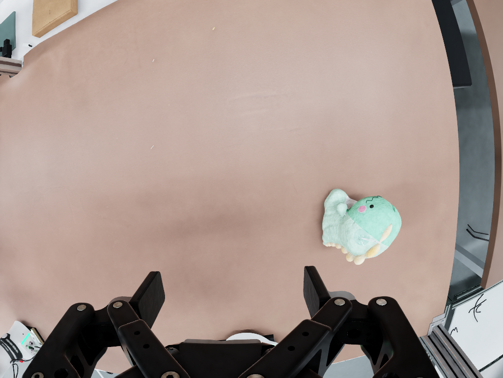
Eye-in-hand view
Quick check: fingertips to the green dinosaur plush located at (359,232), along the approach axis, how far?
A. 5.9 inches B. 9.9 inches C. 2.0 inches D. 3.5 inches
B. 9.9 inches
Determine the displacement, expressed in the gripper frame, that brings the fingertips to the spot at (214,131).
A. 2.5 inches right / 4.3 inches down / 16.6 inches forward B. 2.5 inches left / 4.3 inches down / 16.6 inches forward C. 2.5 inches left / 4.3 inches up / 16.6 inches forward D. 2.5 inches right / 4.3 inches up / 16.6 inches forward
C. 2.5 inches left / 4.3 inches up / 16.6 inches forward
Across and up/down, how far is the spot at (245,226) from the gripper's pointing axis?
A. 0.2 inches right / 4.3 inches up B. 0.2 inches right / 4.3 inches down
B. 0.2 inches right / 4.3 inches down
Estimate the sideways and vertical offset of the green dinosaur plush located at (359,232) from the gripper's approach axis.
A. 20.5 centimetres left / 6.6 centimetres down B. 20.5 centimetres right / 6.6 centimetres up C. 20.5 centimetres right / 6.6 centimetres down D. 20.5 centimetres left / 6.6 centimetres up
C. 20.5 centimetres right / 6.6 centimetres down
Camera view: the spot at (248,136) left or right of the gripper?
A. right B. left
A. right
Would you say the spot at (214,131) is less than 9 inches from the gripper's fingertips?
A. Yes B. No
B. No
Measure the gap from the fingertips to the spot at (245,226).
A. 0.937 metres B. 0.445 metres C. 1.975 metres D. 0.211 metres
B. 0.445 metres
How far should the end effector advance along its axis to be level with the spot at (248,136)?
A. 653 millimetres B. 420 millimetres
B. 420 millimetres
